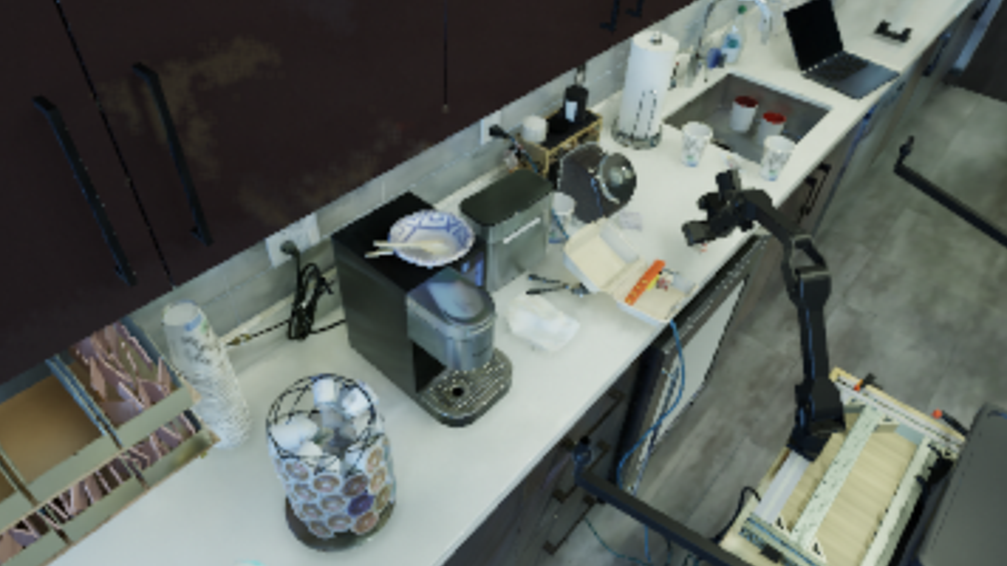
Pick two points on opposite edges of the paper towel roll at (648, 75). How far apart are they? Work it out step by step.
Actual size ~ 31.6 cm
Edges: (637, 135), (657, 31)
Apparent size = sqrt((657 - 637)**2 + (135 - 31)**2) = 106 px
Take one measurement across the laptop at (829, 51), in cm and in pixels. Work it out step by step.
Actual size ~ 43.4 cm
Edges: (790, 8), (867, 93)
Apparent size = sqrt((867 - 790)**2 + (93 - 8)**2) = 115 px
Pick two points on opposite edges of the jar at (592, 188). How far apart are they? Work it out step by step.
Actual size ~ 20.5 cm
Edges: (575, 147), (605, 217)
Apparent size = sqrt((605 - 575)**2 + (217 - 147)**2) = 76 px
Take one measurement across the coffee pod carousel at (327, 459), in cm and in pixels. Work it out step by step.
Actual size ~ 31.3 cm
Edges: (310, 376), (347, 548)
Apparent size = sqrt((347 - 310)**2 + (548 - 376)**2) = 176 px
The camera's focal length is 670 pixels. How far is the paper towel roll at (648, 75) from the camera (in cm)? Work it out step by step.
Distance from the camera = focal length * actual size / apparent size = 670 * 31.6 / 106 = 199.7 cm
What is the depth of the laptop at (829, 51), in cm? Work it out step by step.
Distance from the camera = focal length * actual size / apparent size = 670 * 43.4 / 115 = 252.9 cm
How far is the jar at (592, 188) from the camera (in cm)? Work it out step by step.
Distance from the camera = focal length * actual size / apparent size = 670 * 20.5 / 76 = 180.7 cm
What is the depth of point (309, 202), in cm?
90.4
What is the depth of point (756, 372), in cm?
261.2
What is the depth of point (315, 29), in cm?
78.1
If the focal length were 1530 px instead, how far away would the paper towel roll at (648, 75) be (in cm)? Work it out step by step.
Distance from the camera = focal length * actual size / apparent size = 1530 * 31.6 / 106 = 456.1 cm
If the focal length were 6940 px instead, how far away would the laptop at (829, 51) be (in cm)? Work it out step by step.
Distance from the camera = focal length * actual size / apparent size = 6940 * 43.4 / 115 = 2619.1 cm
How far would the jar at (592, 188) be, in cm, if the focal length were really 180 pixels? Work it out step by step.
Distance from the camera = focal length * actual size / apparent size = 180 * 20.5 / 76 = 48.6 cm
